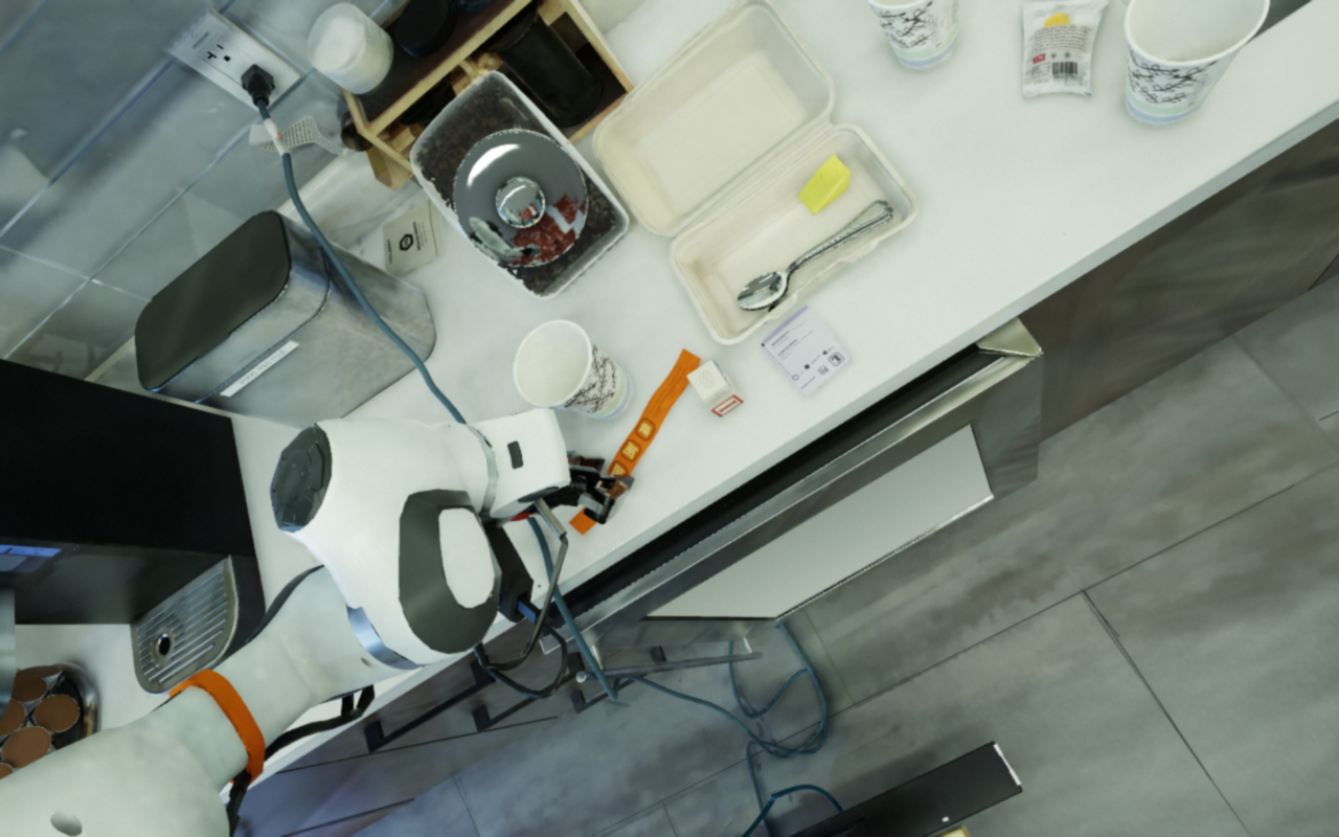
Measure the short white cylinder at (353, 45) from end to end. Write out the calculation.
True size ≈ 7.5 cm
Endpoints: (327, 76), (373, 22)
Size in the image = √((373 - 327)² + (76 - 22)²) = 71 px
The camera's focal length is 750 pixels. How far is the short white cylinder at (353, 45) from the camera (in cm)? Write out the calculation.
Depth = focal length · true size / size in the image = 750 · 7.5 / 71 = 79.2 cm
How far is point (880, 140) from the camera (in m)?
0.756
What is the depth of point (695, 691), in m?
1.591
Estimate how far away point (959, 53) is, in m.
0.742
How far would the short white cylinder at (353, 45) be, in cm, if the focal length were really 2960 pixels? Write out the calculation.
Depth = focal length · true size / size in the image = 2960 · 7.5 / 71 = 312.7 cm
